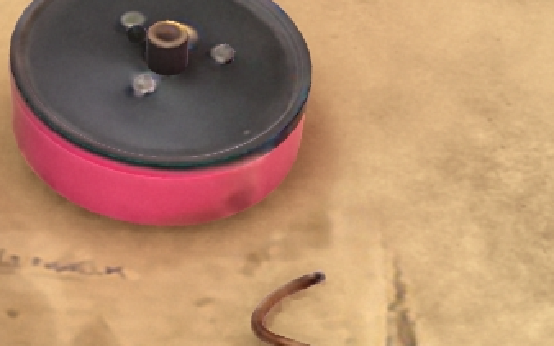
Less than 3 feet between the lens and the bent copper wire near <294, 284>? no
How far off is the surface at <433, 202> from whoever took this picture? Tell me briefly. About 4.4 feet from the camera.
Determine the distance from the surface at <433, 202> to the bent copper wire near <294, 284>. Tell me briefly. 0.2 feet or so.
The round pink container near <261, 174> — depth? Tell me briefly. Looks like 4.3 feet.
how far between the round pink container near <261, 174> and the surface at <54, 181>
Tell me briefly. Somewhere around 0.2 feet.
How far away does the surface at <54, 181> sit from the point where this was shot? Tell me briefly. Looks like 4.3 feet.
